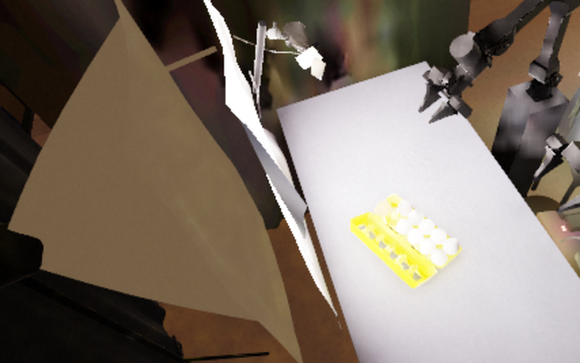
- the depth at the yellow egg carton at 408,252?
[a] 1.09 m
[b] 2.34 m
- [a] 1.09 m
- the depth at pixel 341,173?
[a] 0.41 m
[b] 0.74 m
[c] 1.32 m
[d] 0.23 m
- [c] 1.32 m
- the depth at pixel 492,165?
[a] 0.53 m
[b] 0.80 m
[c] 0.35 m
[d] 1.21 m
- [d] 1.21 m
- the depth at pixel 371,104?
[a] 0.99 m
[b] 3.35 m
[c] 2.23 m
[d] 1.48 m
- [d] 1.48 m
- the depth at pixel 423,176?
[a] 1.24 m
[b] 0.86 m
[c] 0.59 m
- [a] 1.24 m
